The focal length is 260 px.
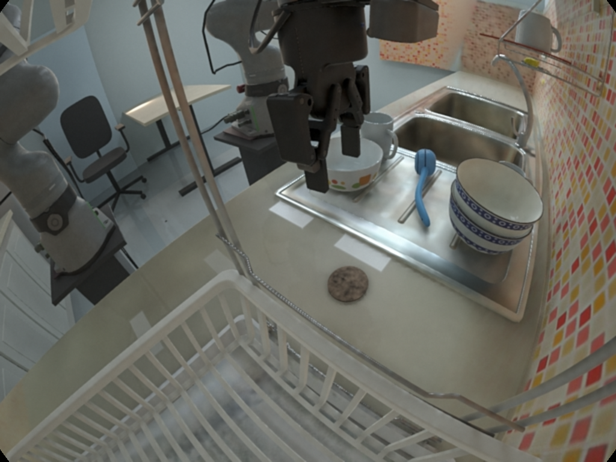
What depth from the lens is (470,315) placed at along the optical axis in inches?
11.41

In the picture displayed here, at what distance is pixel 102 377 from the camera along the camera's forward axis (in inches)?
6.10

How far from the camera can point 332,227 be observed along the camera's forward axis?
439 mm

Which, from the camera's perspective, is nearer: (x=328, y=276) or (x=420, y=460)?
(x=420, y=460)

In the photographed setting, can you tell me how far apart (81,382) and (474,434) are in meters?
0.500

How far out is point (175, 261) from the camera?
1.387 ft

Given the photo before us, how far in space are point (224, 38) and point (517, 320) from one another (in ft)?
2.647

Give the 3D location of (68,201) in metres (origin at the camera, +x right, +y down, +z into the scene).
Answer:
(-0.457, -0.057, 0.346)

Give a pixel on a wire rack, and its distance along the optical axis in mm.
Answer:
[502,58], 277 mm

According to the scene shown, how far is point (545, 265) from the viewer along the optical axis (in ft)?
1.029

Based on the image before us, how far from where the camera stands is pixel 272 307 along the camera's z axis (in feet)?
0.631

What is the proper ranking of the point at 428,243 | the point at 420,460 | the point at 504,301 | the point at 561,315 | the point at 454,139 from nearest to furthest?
the point at 420,460
the point at 561,315
the point at 504,301
the point at 428,243
the point at 454,139

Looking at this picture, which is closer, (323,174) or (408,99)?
(323,174)

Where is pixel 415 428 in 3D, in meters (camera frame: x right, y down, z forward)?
(0.099, 0.180, 0.175)

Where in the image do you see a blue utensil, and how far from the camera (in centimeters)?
(425, 158), 47.6 centimeters

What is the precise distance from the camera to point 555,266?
0.903 feet

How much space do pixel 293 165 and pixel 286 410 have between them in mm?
504

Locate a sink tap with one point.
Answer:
(520, 144)

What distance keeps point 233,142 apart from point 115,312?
53.0 centimetres

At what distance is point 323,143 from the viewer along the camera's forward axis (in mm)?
207

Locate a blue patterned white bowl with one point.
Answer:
[477, 234]

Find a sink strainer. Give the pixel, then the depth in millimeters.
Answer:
(344, 281), 355 millimeters
